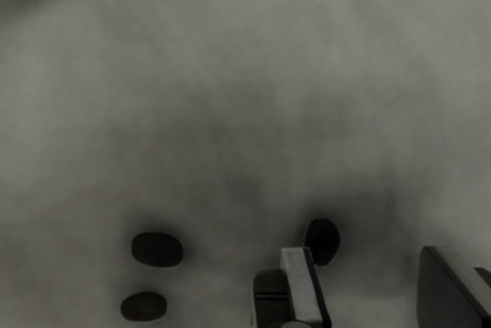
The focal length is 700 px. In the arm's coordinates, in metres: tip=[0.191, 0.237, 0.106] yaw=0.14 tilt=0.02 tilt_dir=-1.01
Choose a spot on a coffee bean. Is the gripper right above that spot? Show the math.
Coffee bean: at (317, 233)
Spot straight below the gripper: (353, 266)
Gap right in the image ≈ -0.010 m
Gap up in the image ≈ 0.010 m
Image right, in the arm's axes = (cos(yaw), sin(yaw)) = (cos(0.14), sin(0.14)) = (0.990, 0.140)
Image up, in the arm's axes = (-sin(yaw), cos(yaw)) = (-0.140, 0.990)
Move = gap right * image right + gap up * image up = -0.010 * (0.990, 0.140) + 0.010 * (-0.140, 0.990) = (-0.011, 0.009) m
New position = tip + move = (0.191, 0.237) + (-0.011, 0.009) = (0.180, 0.246) m
Length of the move = sqrt((-0.011)^2 + 0.009^2) = 0.014 m
Lined up (within 0.02 m)? 0.014 < 0.02, so yes
